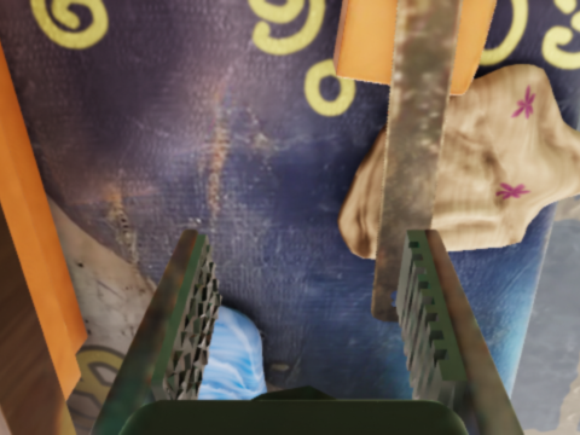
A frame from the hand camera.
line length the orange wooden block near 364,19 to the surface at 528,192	12.0 centimetres.
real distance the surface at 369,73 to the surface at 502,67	7.7 centimetres.
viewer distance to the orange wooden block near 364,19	17.8 centimetres.
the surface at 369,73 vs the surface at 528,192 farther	The surface at 528,192.
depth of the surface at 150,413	3.1 centimetres.
